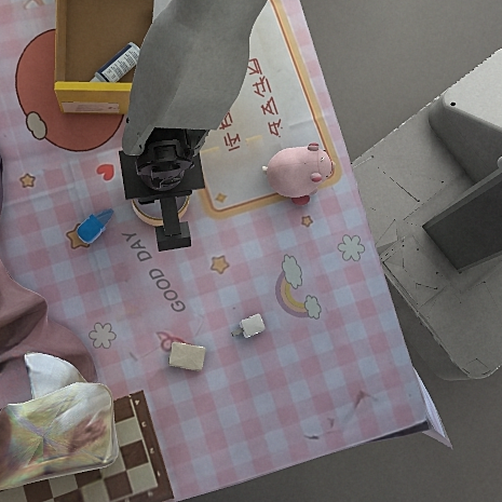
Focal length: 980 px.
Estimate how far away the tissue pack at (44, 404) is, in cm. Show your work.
Physical span ≈ 15.7 cm
Endpoints: (39, 353), (53, 478)
Span in pixels = √((53 − 39)² + (478 − 353)²) = 126 px
Depth = focal length × physical span ÷ span in pixels = 980 × 15.7 ÷ 126 = 122.1 cm
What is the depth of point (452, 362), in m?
1.920
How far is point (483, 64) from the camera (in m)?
1.968
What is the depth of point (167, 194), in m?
1.270
